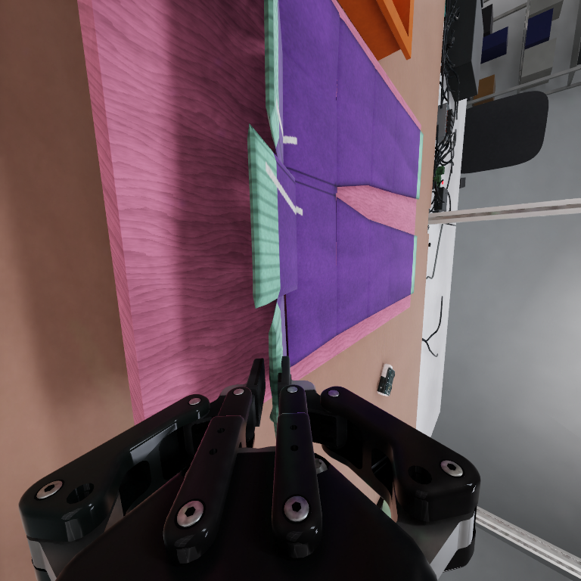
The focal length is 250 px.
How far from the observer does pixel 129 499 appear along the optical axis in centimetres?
8.7

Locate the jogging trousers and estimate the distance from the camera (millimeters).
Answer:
[298,88], 197 millimeters

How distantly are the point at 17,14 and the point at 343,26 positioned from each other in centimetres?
25.0

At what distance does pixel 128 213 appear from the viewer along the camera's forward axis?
12.2 centimetres

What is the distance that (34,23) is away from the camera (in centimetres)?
14.4

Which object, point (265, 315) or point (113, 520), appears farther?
point (265, 315)

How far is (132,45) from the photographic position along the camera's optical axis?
11.7 cm

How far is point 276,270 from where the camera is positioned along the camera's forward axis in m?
0.15

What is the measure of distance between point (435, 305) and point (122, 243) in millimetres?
1361

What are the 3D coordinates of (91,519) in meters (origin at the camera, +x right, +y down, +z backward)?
(-0.053, 0.061, -0.066)

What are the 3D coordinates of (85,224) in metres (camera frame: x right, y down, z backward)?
(-0.141, -0.045, -0.170)

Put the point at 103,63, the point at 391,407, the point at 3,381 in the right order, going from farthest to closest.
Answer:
1. the point at 391,407
2. the point at 3,381
3. the point at 103,63

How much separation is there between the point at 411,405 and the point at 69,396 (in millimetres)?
1105

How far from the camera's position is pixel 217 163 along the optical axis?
15.6 centimetres

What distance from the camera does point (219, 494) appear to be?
0.208 feet

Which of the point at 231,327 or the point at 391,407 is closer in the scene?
the point at 231,327

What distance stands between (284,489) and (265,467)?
16 mm

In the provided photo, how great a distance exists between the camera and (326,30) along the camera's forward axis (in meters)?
0.22
